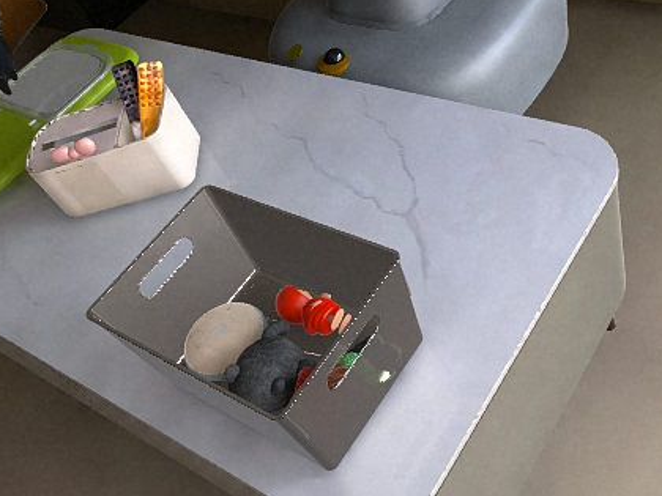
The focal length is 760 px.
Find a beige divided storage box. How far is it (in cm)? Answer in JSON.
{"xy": [98, 186], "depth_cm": 108.1}
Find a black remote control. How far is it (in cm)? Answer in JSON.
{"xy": [125, 88], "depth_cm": 109.6}
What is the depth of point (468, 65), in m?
1.329
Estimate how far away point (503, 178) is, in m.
0.954
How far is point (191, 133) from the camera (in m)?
1.137
